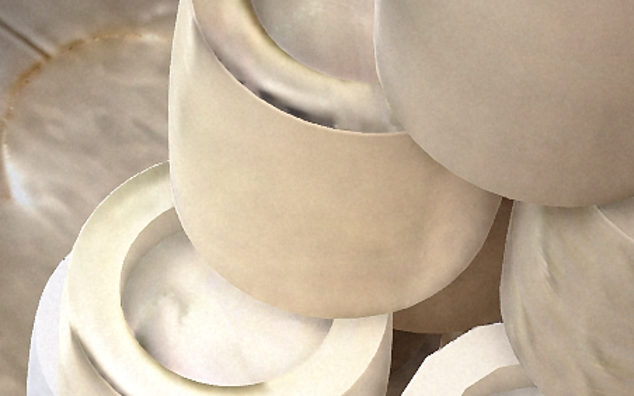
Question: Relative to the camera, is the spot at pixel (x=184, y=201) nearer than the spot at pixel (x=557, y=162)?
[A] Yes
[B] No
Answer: B

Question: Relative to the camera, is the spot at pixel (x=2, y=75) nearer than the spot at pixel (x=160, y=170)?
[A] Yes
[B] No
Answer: B

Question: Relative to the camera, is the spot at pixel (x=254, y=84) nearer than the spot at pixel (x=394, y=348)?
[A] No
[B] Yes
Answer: B

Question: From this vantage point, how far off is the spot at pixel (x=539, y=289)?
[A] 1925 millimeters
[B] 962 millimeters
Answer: B

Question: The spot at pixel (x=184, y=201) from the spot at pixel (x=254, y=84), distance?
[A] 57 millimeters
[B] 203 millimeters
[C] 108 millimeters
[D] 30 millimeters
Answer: C

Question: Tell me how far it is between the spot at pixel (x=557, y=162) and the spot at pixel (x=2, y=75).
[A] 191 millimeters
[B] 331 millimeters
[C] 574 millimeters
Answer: C

